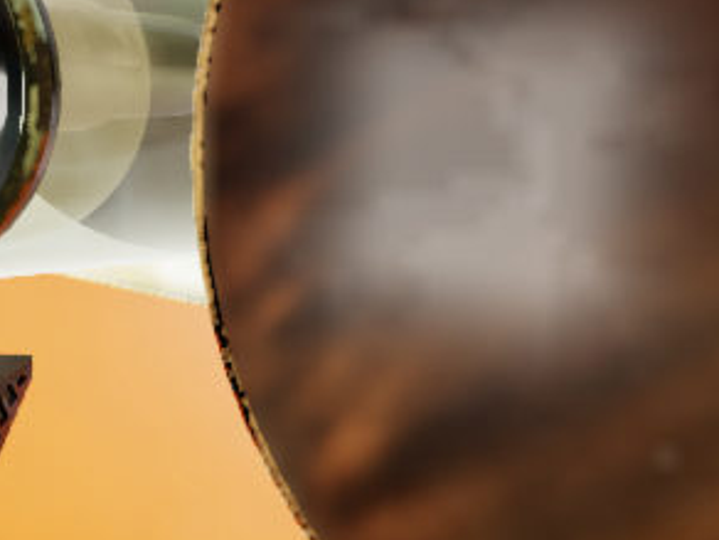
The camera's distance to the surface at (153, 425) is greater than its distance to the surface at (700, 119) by 25.9 cm.
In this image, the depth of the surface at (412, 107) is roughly 7.5 cm.
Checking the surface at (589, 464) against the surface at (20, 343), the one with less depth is the surface at (589, 464).
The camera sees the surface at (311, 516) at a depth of 8.5 cm.
